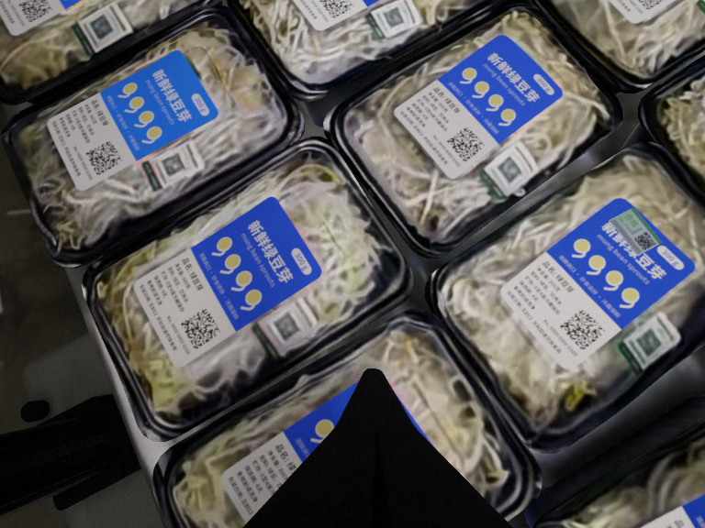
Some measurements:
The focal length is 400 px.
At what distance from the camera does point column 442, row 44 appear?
Roughly 28.1 cm.
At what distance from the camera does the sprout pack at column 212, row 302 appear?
Roughly 23.6 cm.
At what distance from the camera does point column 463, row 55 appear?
Roughly 27.1 cm.
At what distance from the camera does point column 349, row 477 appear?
Roughly 6.0 cm.
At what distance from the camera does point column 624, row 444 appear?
Roughly 27.2 cm.
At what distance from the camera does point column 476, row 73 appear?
Roughly 26.6 cm.
